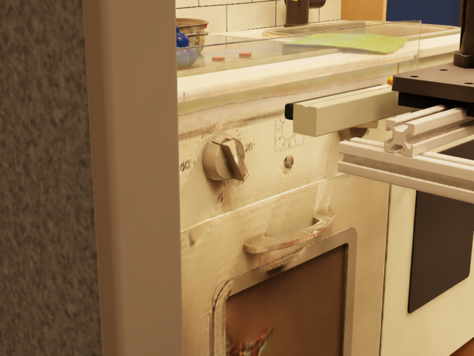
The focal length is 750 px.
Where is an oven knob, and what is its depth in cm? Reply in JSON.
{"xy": [218, 155], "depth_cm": 60.3}
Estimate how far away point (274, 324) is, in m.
0.73
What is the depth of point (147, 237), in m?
0.37
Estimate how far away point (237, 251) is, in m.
0.66
